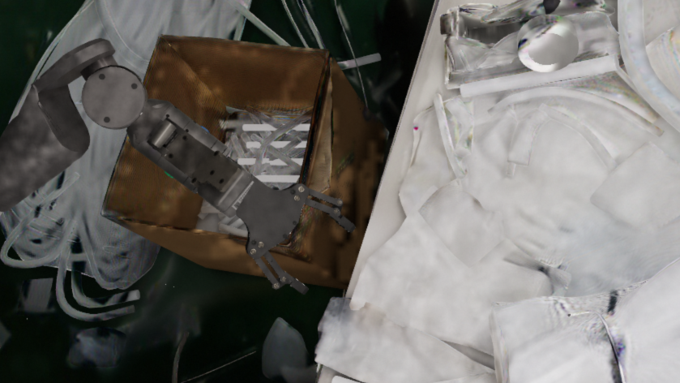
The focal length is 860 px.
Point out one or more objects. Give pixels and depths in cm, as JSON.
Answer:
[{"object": "white flat sheet", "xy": [344, 336], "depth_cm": 112.2}, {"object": "translucent tubes", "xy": [288, 153], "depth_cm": 187.6}]

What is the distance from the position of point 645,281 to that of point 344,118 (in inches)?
37.17

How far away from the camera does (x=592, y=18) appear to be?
1048 millimetres

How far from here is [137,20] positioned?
7.287 ft

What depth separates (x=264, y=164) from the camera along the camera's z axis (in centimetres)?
187.6

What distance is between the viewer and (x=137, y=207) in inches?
69.13

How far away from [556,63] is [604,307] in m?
0.36

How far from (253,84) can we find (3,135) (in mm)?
1004

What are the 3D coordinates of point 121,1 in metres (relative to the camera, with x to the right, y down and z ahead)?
(-0.568, -0.495, 2.272)

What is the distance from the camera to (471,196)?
104.2 centimetres

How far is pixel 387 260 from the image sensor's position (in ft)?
3.67

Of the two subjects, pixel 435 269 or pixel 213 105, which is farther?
pixel 213 105

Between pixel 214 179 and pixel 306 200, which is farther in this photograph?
pixel 306 200

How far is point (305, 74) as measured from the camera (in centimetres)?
172.7

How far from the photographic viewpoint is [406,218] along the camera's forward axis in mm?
1123

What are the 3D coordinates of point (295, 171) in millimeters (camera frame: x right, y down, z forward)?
(-95, -42, 1845)

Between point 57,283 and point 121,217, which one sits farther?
point 57,283

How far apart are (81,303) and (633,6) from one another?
4.813 feet
